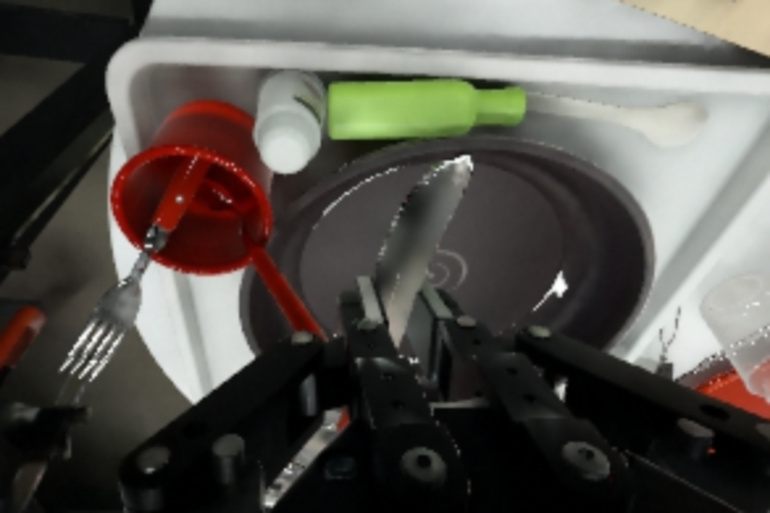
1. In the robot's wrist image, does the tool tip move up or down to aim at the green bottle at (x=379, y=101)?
up
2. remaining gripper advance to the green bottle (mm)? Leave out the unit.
118
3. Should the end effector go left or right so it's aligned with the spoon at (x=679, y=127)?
right
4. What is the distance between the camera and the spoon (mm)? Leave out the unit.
310
